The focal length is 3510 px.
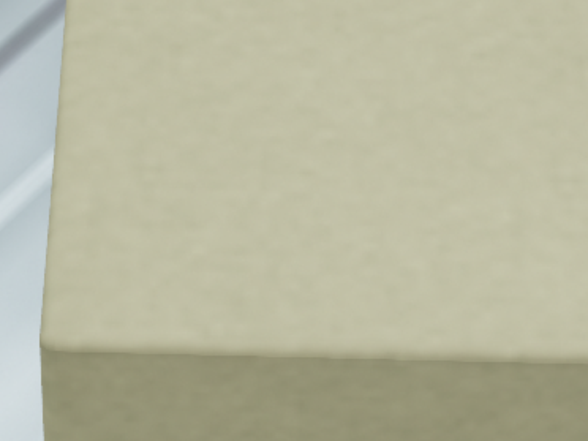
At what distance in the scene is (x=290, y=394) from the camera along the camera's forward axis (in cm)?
29.8

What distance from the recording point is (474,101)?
31.2 cm

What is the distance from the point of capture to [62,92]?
31.2cm

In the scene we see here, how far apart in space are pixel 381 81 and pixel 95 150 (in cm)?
2.7

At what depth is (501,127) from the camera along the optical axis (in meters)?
0.310

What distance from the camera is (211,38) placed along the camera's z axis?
31.6 centimetres

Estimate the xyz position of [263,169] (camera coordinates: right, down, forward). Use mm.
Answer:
(-3, -4, 306)

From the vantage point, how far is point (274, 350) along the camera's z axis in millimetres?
294

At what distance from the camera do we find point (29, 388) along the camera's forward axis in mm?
376

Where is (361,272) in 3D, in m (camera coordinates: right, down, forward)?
(0.006, 0.004, 0.299)

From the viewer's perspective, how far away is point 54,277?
298mm

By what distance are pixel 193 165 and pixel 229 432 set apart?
2.4 cm

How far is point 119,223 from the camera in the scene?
0.991 ft

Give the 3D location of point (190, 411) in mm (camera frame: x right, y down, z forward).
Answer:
(-9, 16, 300)
